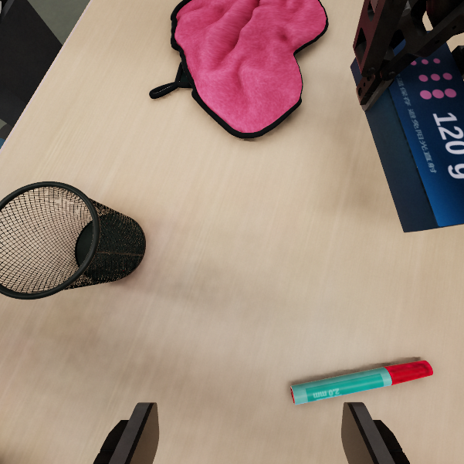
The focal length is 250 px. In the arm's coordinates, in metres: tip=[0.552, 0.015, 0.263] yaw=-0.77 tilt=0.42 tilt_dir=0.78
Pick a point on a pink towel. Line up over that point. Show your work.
Pink towel: at (255, 70)
Going straight down, the gripper lands at: (246, 329)
Gap right in the picture: about 0.011 m
Gap up in the picture: about 0.312 m
Picture right, in the arm's axes = (cos(yaw), sin(yaw)) = (cos(-0.77), sin(-0.77)) = (0.718, -0.696)
Picture up, in the arm's axes = (-sin(yaw), cos(yaw)) = (0.696, 0.718)
Move = gap right * picture right + gap up * picture up = 0.011 * (0.718, -0.696) + 0.312 * (0.696, 0.718) = (0.225, 0.216) m
Goal = tip + move = (0.552, 0.015) + (0.225, 0.216) = (0.777, 0.231) m
Distance to move = sqrt(0.225^2 + 0.216^2) = 0.312 m
Lined up before the move (within 0.02 m)? 0.312 >= 0.02, so no
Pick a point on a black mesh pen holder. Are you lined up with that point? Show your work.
Black mesh pen holder: at (93, 242)
Going straight down, the gripper lands at: (246, 329)
Gap right in the picture: about -0.118 m
Gap up in the picture: about 0.082 m
Picture right, in the arm's axes = (cos(yaw), sin(yaw)) = (cos(-0.77), sin(-0.77)) = (0.718, -0.696)
Picture up, in the arm's axes = (-sin(yaw), cos(yaw)) = (0.696, 0.718)
Move = gap right * picture right + gap up * picture up = -0.118 * (0.718, -0.696) + 0.082 * (0.696, 0.718) = (-0.028, 0.141) m
Goal = tip + move = (0.552, 0.015) + (-0.028, 0.141) = (0.524, 0.156) m
Distance to move = sqrt((-0.028)^2 + 0.141^2) = 0.144 m
Lined up (within 0.02 m)? 0.144 >= 0.02, so no
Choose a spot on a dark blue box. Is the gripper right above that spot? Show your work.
Dark blue box: at (419, 133)
Going straight down, the gripper lands at: (246, 329)
Gap right in the picture: about 0.125 m
Gap up in the picture: about 0.158 m
Picture right, in the arm's axes = (cos(yaw), sin(yaw)) = (cos(-0.77), sin(-0.77)) = (0.718, -0.696)
Picture up, in the arm's axes = (-sin(yaw), cos(yaw)) = (0.696, 0.718)
Move = gap right * picture right + gap up * picture up = 0.125 * (0.718, -0.696) + 0.158 * (0.696, 0.718) = (0.200, 0.026) m
Goal = tip + move = (0.552, 0.015) + (0.200, 0.026) = (0.752, 0.041) m
Distance to move = sqrt(0.200^2 + 0.026^2) = 0.202 m
Lined up (within 0.02 m)? 0.202 >= 0.02, so no
